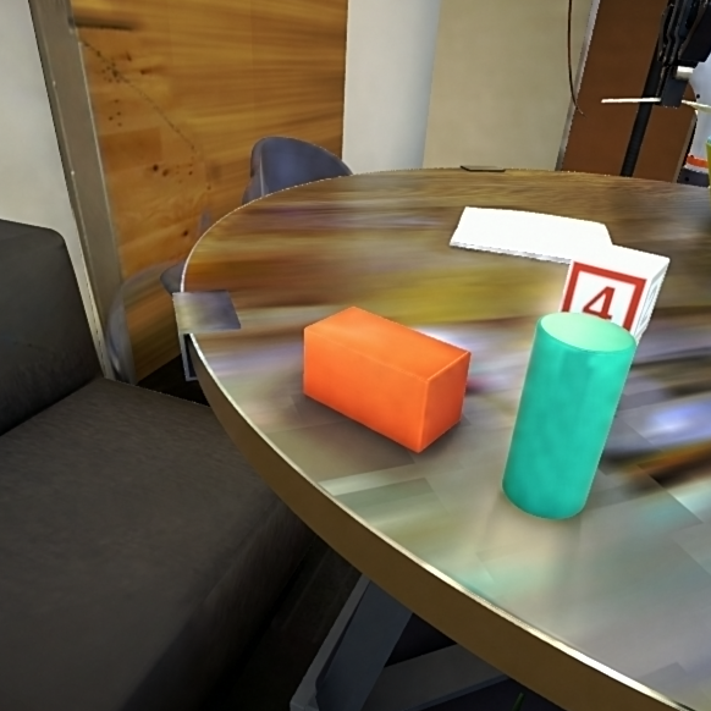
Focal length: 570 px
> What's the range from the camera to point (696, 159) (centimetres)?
About 100.0 centimeters.
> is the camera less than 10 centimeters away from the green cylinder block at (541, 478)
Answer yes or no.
No.
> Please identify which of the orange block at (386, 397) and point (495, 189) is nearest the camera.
The orange block at (386, 397).
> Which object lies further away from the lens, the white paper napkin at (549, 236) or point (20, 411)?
Point (20, 411).
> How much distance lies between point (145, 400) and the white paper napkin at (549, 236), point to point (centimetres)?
About 122.6 centimeters.
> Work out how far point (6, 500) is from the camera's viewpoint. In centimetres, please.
About 110.7 centimeters.
